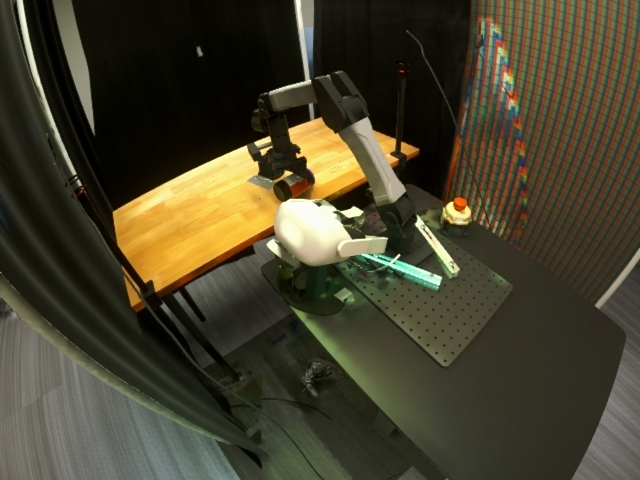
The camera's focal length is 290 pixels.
The white vr headset at x=303, y=238 has a depth from the camera of 53.6 cm.
The range from the camera to the stop button at x=451, y=216 is 76.8 cm.
In this image, the depth of the point at x=461, y=319 is roughly 59.1 cm.
In the depth comparison of the point at x=224, y=453 and the point at x=400, y=389, the closer one is the point at x=400, y=389.
The point at x=273, y=136 sits 80.1 cm from the camera.
The depth of the point at x=92, y=353 is 31.7 cm.
